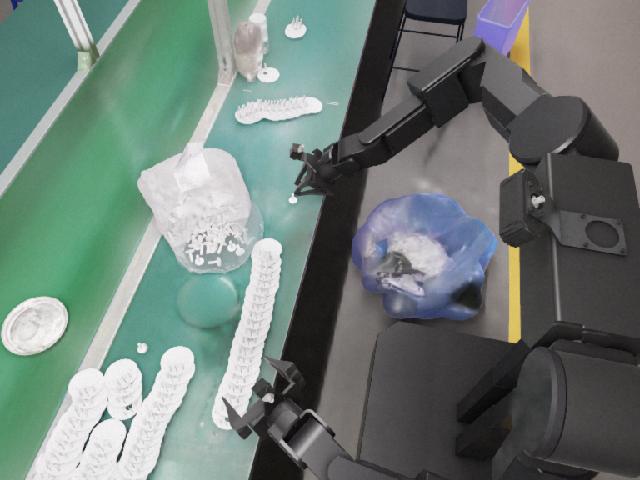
Input: Can you measure the metal dish located at (x=46, y=319) to the metal rail located at (x=124, y=298)? Reply in plain English.
Output: Approximately 16 cm.
Input: How far is the blue plastic bag located at (x=435, y=272) from the spot at pixel (x=291, y=268)? Reply in plain English.
Output: Roughly 80 cm.
Input: What's the camera depth reading for the blue plastic bag located at (x=435, y=272)? Reply in plain English.
Output: The camera is 178 cm from the blue plastic bag located at (x=435, y=272).
